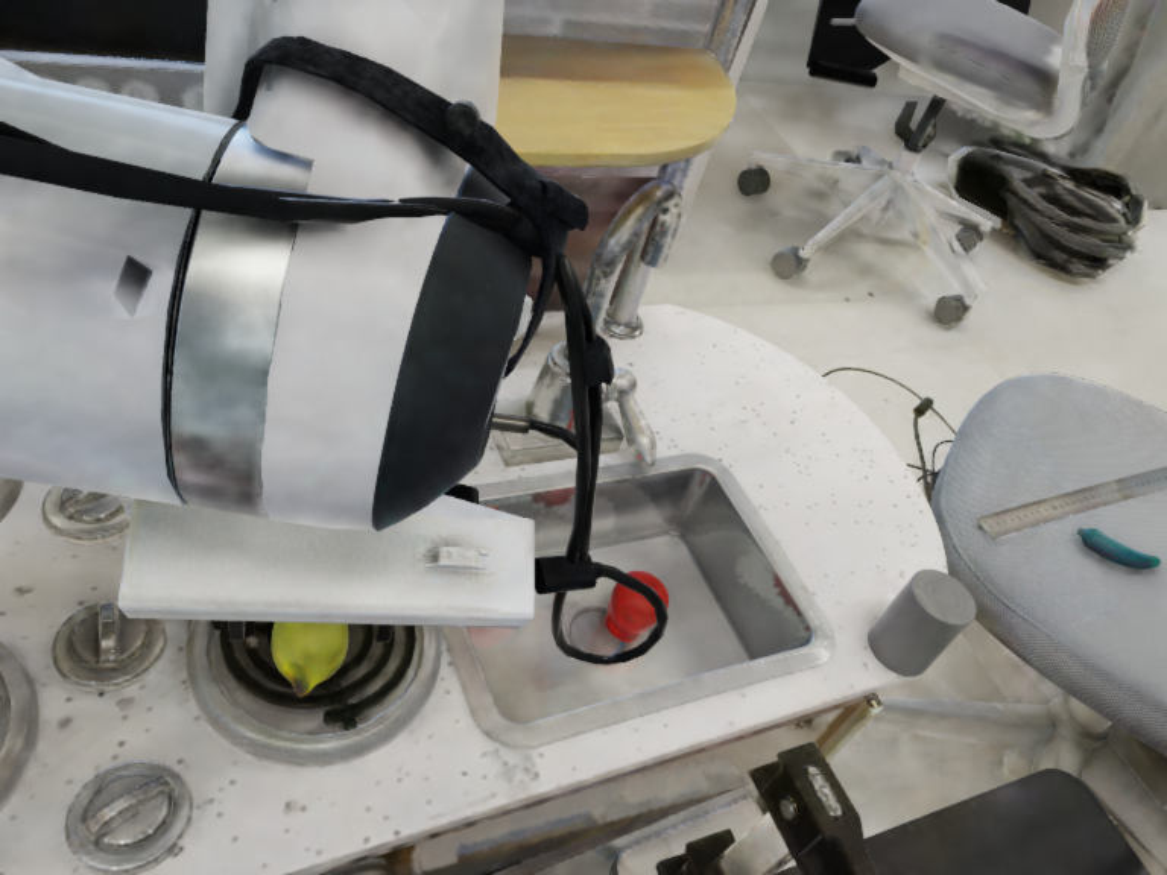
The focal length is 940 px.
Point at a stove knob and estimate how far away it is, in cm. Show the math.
Pixel: (116, 816)
Edges: (126, 849), (130, 773)
Size in pixels = sqrt((130 - 126)^2 + (849 - 773)^2) = 76 px
Real size: about 3.4 cm
Depth = focal length * real size / size in pixels = 940 * 3.4 / 76 = 42.1 cm
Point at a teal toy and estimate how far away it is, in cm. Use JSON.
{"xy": [1148, 561], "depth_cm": 88.7}
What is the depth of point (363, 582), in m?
0.308
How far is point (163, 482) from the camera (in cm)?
21.1
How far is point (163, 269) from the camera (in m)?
0.187
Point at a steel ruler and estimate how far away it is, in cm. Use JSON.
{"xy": [1073, 505], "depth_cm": 93.8}
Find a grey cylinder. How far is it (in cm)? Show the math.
Pixel: (897, 640)
Edges: (882, 663), (958, 580)
Size in pixels = sqrt((958 - 882)^2 + (663 - 580)^2) = 113 px
Real size: about 7.3 cm
Depth = focal length * real size / size in pixels = 940 * 7.3 / 113 = 60.7 cm
